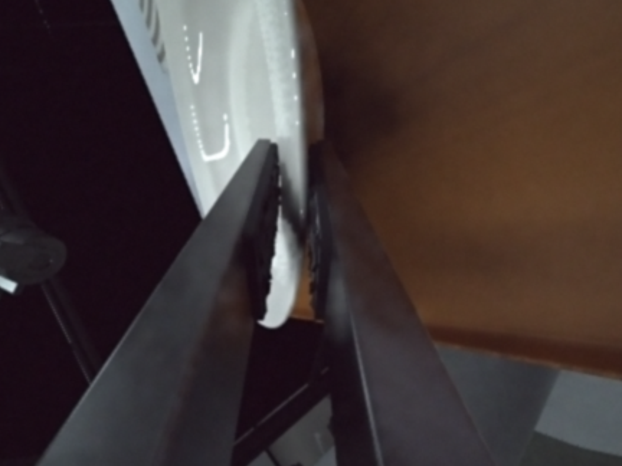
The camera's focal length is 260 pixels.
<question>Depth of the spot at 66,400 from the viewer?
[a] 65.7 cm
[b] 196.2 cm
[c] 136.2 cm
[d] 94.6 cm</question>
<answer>d</answer>
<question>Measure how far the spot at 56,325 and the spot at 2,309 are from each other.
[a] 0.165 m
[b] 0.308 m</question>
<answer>a</answer>
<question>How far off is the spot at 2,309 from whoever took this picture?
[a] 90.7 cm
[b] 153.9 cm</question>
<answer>a</answer>
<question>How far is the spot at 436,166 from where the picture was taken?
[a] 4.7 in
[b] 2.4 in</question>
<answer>a</answer>
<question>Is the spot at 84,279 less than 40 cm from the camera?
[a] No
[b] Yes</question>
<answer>a</answer>
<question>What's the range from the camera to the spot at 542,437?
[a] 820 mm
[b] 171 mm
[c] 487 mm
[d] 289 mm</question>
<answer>a</answer>
